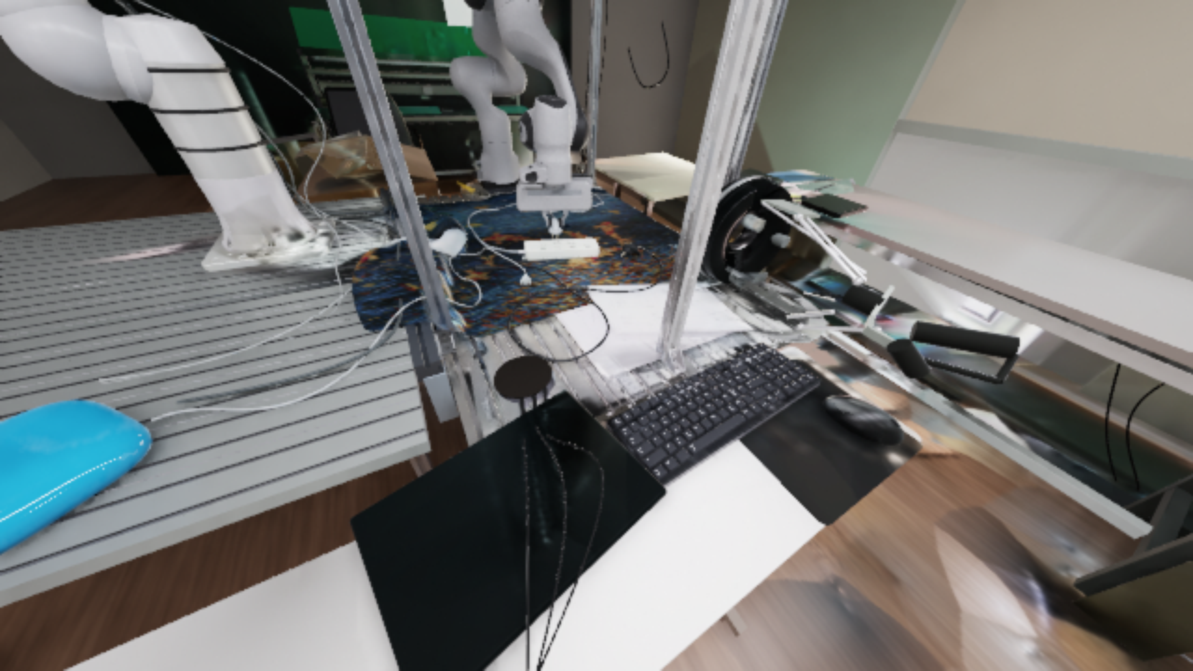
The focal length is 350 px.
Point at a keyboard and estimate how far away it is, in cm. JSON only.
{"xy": [731, 403], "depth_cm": 57.9}
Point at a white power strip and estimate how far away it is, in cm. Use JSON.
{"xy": [560, 246], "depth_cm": 97.1}
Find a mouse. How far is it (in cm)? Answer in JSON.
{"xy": [873, 420], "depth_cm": 54.6}
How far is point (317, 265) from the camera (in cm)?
74.8
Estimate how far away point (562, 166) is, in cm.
84.6
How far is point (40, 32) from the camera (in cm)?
49.4
